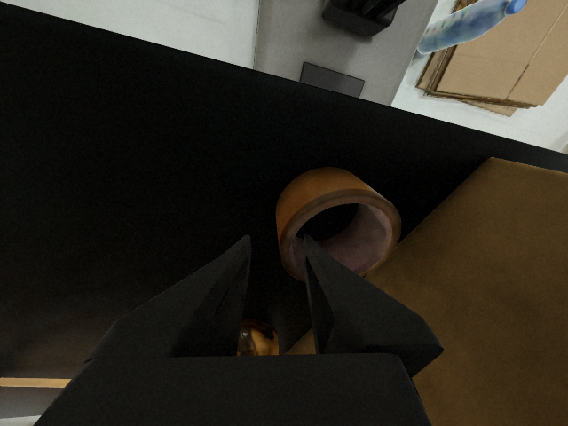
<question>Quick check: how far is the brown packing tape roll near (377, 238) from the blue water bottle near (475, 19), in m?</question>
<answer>0.791 m</answer>
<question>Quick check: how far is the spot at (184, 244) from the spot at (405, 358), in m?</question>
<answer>0.172 m</answer>
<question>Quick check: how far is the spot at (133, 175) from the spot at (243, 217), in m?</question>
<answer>0.084 m</answer>
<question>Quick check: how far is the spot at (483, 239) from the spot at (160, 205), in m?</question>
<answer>0.253 m</answer>
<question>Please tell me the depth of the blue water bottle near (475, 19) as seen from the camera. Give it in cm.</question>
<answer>46.6 cm</answer>
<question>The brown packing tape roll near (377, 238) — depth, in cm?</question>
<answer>13.0 cm</answer>
